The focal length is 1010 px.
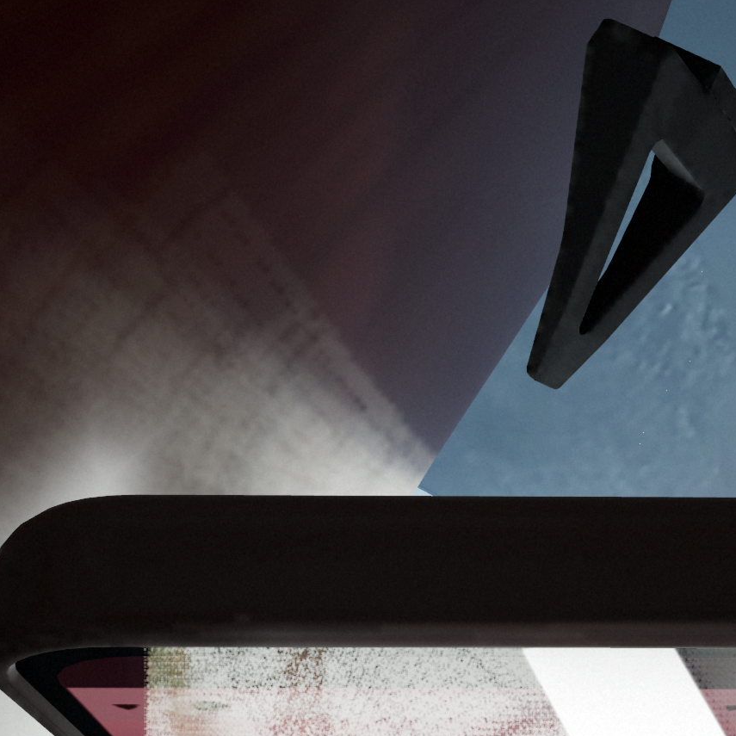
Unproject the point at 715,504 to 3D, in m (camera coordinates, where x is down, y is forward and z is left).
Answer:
(0.008, 0.060, -0.021)

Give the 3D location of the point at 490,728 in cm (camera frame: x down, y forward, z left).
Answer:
(2.7, 7.4, -0.9)

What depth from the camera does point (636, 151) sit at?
21.4 cm

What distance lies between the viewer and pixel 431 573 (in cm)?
5.7

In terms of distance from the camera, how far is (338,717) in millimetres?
71

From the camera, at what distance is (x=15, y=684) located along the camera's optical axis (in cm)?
6.4

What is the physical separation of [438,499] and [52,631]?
23 mm

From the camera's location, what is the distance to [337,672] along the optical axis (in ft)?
0.203

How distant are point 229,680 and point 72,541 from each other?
0.045 feet

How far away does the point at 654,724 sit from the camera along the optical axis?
0.240 feet

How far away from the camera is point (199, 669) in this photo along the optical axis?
0.201ft

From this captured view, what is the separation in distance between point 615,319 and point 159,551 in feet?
0.667

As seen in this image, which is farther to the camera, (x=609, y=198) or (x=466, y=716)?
(x=609, y=198)

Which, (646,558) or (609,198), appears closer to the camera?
(646,558)

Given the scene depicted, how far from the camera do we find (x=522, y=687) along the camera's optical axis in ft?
0.212

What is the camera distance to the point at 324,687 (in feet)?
0.212

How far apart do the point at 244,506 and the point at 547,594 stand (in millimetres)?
18

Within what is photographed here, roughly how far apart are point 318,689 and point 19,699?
0.020 m

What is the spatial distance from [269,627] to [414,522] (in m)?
0.010

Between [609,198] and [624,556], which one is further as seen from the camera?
[609,198]

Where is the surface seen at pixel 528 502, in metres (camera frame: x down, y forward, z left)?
(0.008, 0.060, -0.010)
